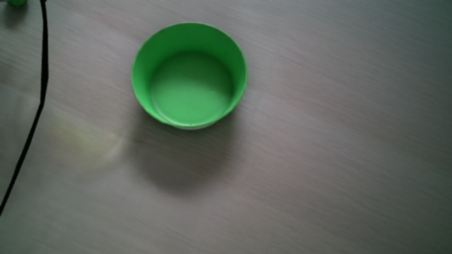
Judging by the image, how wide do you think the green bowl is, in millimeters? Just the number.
112

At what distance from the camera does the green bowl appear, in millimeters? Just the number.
686

